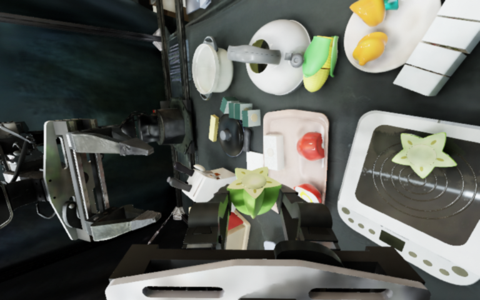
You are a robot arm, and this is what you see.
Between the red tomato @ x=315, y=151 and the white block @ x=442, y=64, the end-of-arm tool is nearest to the red tomato.
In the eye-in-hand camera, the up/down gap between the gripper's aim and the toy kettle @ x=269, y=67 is 5.1 inches up.
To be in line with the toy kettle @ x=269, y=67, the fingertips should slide 1.4 inches to the right.
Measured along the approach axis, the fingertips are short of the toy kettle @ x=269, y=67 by 6.7 inches.
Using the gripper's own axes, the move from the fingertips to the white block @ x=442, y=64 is 7.3 inches to the right, 4.7 inches up and 1.1 inches forward.
